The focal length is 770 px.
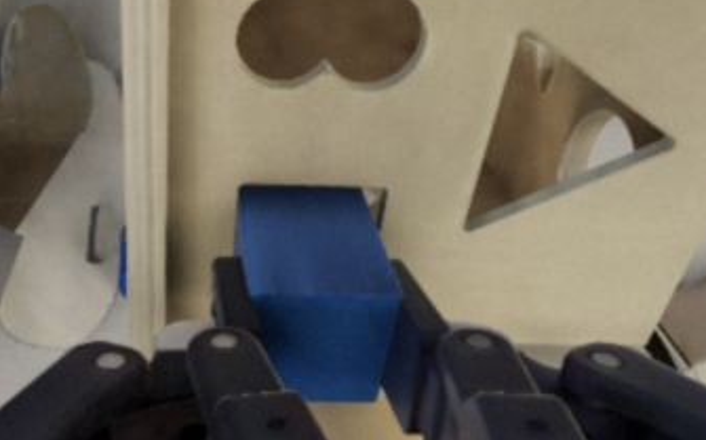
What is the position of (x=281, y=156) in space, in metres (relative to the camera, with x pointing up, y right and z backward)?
(0.014, -0.017, -0.173)

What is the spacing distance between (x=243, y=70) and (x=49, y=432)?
0.09 meters

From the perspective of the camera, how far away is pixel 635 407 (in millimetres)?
124

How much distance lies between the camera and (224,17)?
0.504 ft

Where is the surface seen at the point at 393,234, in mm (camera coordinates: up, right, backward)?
(-4, 8, -190)

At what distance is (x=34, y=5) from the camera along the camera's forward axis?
23.2cm

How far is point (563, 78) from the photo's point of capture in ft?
0.84

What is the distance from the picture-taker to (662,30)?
174 millimetres

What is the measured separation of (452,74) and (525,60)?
0.389 feet

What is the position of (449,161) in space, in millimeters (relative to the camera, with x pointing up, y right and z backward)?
(13, 20, -181)

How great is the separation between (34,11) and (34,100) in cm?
2.8

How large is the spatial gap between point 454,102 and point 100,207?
18.8cm

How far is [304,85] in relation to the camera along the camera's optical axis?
165mm

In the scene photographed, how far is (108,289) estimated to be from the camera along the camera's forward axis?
33.3 cm

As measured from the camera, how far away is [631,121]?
0.22m

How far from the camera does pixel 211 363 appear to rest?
0.12 m
